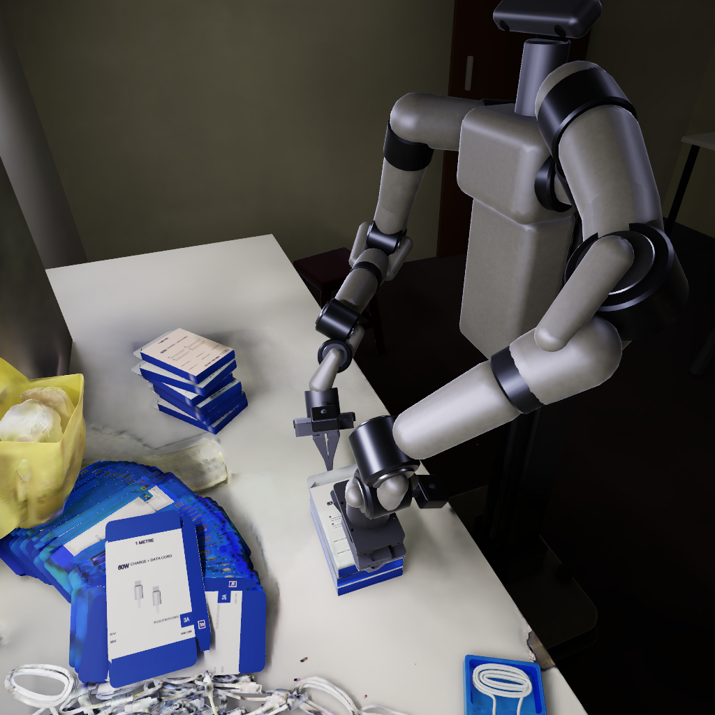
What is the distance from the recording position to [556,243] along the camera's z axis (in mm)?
801

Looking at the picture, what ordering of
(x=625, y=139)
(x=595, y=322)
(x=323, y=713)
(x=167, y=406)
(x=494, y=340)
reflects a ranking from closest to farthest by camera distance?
(x=595, y=322)
(x=625, y=139)
(x=323, y=713)
(x=494, y=340)
(x=167, y=406)

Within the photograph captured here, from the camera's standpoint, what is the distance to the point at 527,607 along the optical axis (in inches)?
51.71

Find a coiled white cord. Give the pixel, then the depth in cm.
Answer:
(524,679), 64.9 cm

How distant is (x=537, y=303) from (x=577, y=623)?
0.888 metres

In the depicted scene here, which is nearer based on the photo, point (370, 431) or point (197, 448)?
point (370, 431)

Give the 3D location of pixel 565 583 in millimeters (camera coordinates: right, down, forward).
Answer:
(534, 579, 1363)

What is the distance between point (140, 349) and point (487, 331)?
0.674 meters

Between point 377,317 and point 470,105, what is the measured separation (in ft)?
5.188

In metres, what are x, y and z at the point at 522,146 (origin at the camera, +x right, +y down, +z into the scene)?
(0.217, -0.277, 0.700)

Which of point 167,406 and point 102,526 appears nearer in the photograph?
point 102,526

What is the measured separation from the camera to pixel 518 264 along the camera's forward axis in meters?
0.815

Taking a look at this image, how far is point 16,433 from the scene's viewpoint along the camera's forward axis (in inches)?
27.58

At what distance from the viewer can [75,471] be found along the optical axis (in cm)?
82.0

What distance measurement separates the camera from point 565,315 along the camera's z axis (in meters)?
0.442

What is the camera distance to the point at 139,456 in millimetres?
972

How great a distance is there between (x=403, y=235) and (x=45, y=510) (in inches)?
30.52

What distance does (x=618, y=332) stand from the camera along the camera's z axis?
0.470 metres
